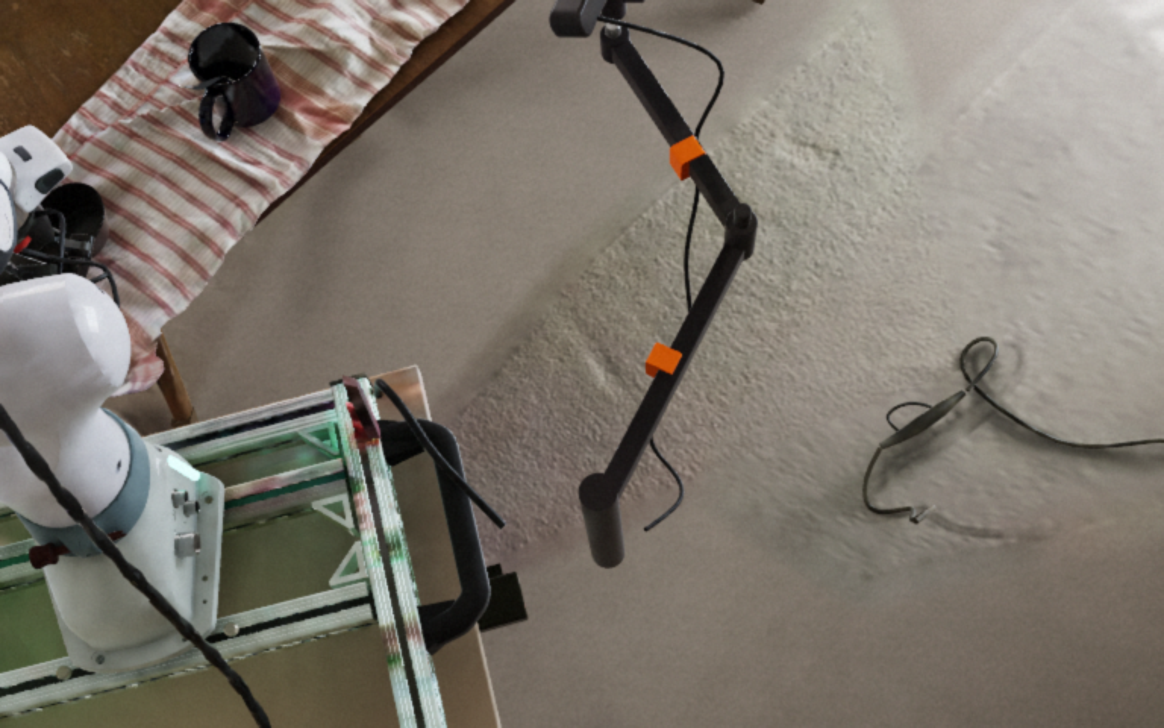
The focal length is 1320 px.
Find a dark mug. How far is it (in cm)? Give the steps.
Pixel: (219, 49)
Endpoints: (204, 29), (249, 127)
Size in the image = √((249 - 204)² + (127 - 29)²) = 108 px
Actual size ≈ 12.1 cm
Depth = focal length × actual size / size in the image = 1320 × 12.1 / 108 = 147.9 cm
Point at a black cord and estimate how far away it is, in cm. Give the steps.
Pixel: (406, 413)
Endpoints: (374, 382), (504, 524)
Size in the image = √((504 - 374)² + (524 - 382)²) = 193 px
Actual size ≈ 19.5 cm
Depth = focal length × actual size / size in the image = 1320 × 19.5 / 193 = 133.4 cm
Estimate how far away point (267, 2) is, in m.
1.63
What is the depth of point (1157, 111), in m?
2.41
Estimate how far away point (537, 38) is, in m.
2.56
